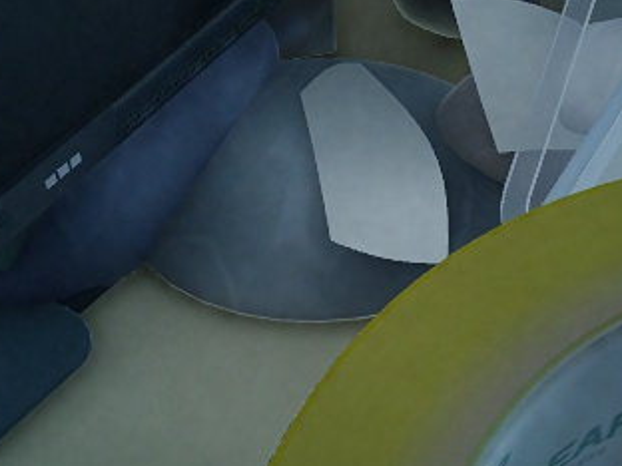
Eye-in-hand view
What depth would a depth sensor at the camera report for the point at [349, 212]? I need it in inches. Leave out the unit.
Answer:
19.7
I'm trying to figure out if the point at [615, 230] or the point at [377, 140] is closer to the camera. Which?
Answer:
point at [615, 230]
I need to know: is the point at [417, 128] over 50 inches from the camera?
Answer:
No
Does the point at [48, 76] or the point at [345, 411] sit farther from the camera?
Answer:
point at [48, 76]
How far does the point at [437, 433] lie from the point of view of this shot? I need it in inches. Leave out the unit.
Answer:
3.4
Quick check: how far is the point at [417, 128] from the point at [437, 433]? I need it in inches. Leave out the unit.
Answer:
18.1
